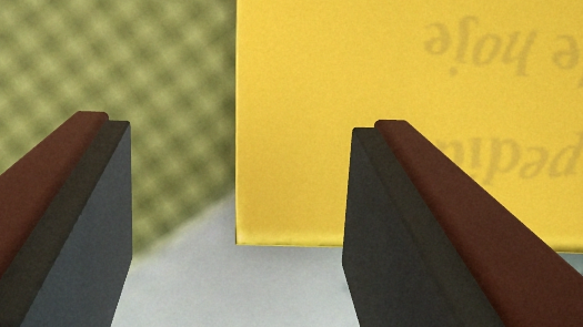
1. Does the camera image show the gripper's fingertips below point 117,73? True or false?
True.
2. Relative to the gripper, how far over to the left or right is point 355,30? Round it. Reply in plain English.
Around 2 cm to the right.
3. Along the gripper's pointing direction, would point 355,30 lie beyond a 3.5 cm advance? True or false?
True.
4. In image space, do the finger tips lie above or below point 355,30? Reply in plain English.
In the picture, the finger tips are below point 355,30.
